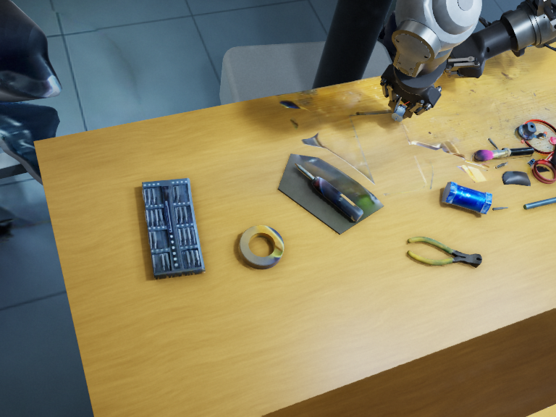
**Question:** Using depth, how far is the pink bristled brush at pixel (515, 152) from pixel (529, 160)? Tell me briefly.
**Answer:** Roughly 3.3 cm.

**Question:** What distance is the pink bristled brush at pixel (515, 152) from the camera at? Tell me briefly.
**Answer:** Roughly 98.8 cm.

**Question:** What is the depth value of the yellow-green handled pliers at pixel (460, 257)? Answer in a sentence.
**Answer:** It's about 86.9 cm away.

